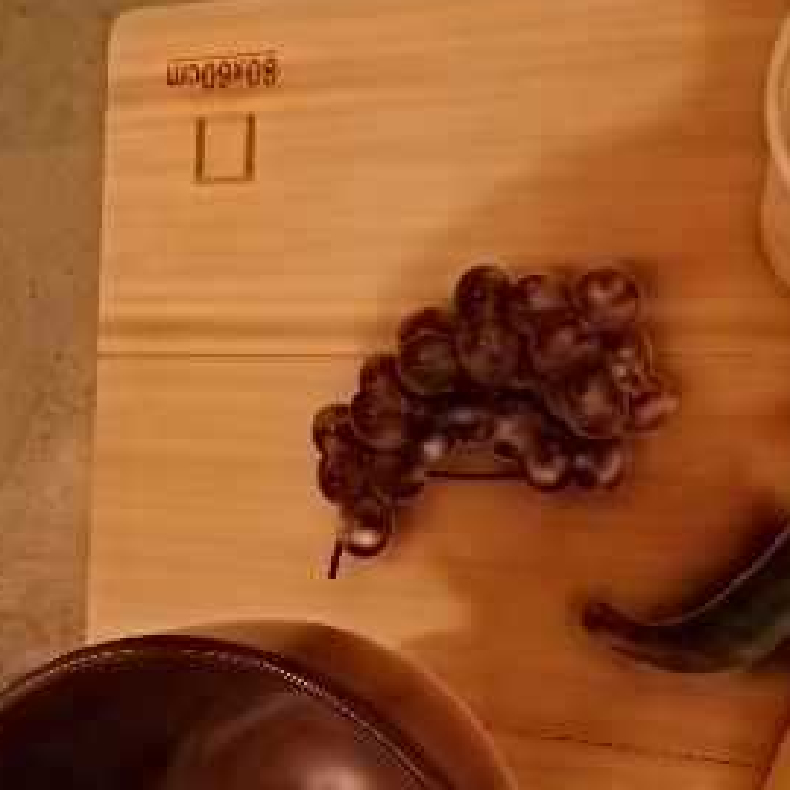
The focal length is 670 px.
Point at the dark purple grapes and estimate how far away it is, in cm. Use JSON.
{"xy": [548, 320], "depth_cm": 22.4}
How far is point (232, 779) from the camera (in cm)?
19.8
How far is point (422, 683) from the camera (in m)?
0.149
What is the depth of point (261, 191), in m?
0.287
